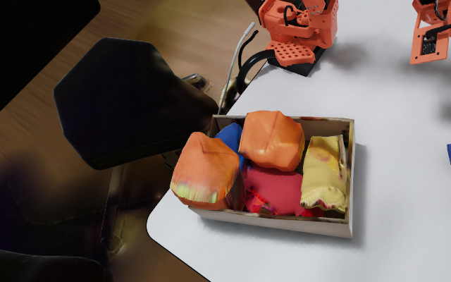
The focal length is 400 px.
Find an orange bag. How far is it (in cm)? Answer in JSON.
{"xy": [262, 140], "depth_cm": 55.9}
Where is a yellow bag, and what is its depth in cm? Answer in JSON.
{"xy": [332, 154], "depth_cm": 55.4}
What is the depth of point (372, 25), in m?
0.709
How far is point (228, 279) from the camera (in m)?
0.542
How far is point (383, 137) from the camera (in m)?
0.594
